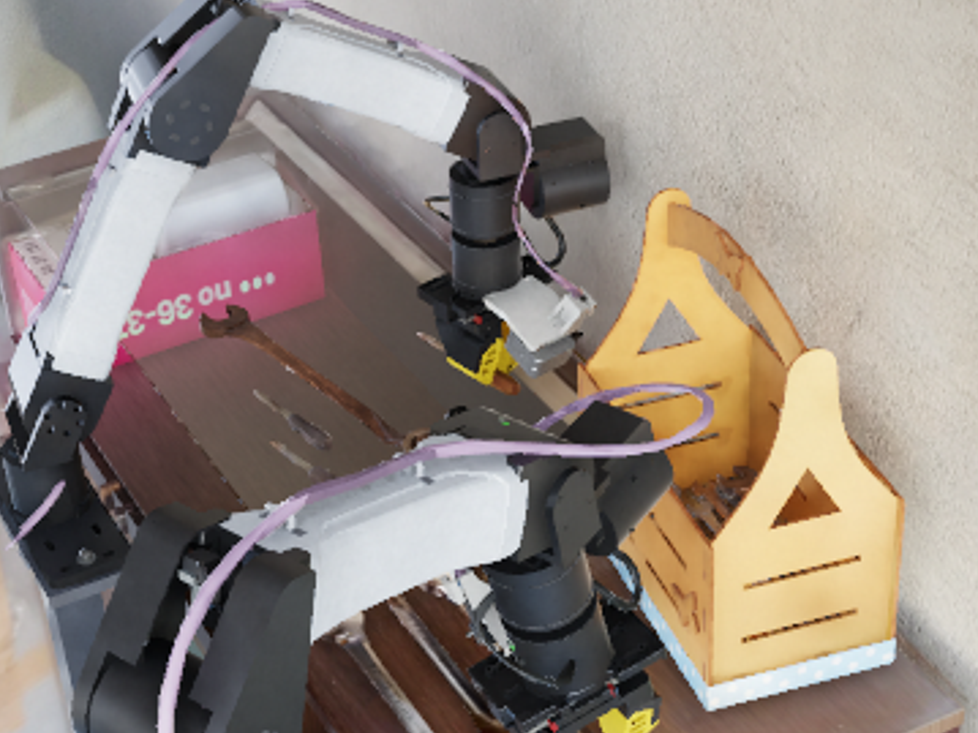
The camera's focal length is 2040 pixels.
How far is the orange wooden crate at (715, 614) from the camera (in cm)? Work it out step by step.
Real size ≈ 35.0 cm
Edge pixels: (645, 221), (820, 680)
Apparent size = √((820 - 645)² + (680 - 221)²) = 491 px
Distance from the camera = focal length × real size / apparent size = 2040 × 35.0 / 491 = 145.4 cm
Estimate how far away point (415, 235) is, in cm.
201.2
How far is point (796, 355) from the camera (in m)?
1.286
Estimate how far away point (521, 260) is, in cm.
173.2
